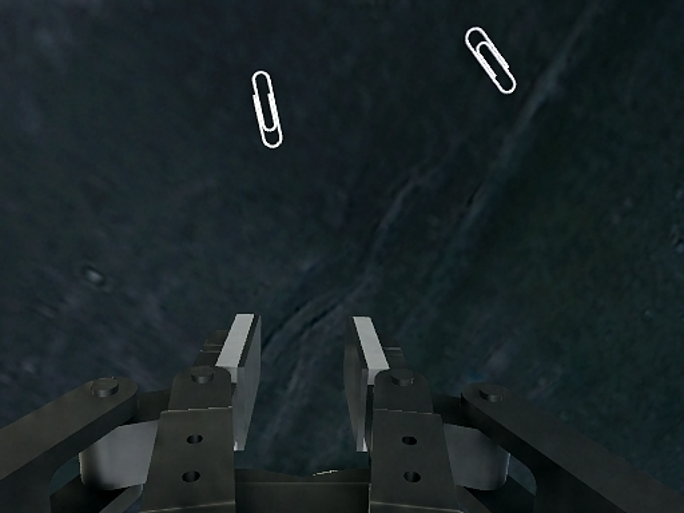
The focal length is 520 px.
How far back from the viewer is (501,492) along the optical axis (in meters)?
0.110

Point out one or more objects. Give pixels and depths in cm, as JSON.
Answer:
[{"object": "paperclip", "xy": [498, 58], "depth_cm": 19.3}]

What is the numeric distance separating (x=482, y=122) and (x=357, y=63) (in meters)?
0.053

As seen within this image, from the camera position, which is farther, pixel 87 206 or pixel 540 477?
pixel 87 206

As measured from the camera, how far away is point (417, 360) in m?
0.225

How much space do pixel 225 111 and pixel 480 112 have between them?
3.85 inches

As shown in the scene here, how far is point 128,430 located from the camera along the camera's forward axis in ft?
0.336

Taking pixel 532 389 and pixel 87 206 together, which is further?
pixel 532 389

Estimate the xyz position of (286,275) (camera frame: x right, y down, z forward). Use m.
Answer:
(-0.023, 0.008, 0.213)

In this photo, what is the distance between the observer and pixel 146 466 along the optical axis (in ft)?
0.346

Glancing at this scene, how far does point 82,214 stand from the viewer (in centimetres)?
20.4

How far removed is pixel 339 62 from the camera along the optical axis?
19.4cm

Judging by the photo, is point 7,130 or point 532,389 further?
point 532,389

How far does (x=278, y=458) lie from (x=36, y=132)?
0.168 meters

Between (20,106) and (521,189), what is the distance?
0.195 m

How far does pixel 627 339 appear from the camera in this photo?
0.226m

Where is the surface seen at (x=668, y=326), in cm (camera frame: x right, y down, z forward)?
(14.2, 3.0, 22.5)

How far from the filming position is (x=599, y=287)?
220 millimetres
